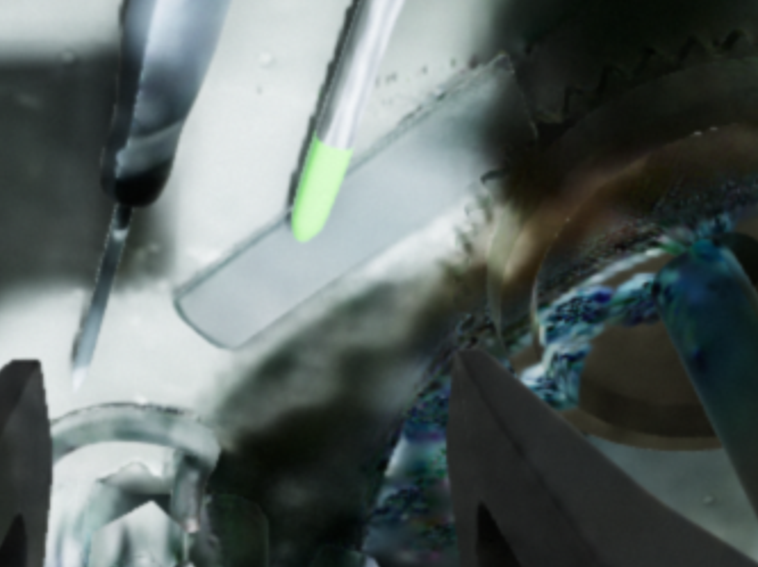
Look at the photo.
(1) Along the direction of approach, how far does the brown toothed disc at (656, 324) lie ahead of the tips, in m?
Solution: roughly 0.190 m
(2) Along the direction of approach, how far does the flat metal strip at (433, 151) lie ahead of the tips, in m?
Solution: roughly 0.194 m
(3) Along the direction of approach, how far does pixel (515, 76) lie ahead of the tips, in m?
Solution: roughly 0.194 m
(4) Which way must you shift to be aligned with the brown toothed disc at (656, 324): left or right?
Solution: right
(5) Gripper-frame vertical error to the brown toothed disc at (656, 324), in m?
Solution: 0.147 m down
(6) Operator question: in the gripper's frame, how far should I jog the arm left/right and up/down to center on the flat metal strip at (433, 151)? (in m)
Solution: 0.055 m to the right; 0.086 m down
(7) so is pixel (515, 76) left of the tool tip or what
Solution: no
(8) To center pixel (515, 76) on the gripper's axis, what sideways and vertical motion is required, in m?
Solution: 0.076 m to the right; 0.061 m down
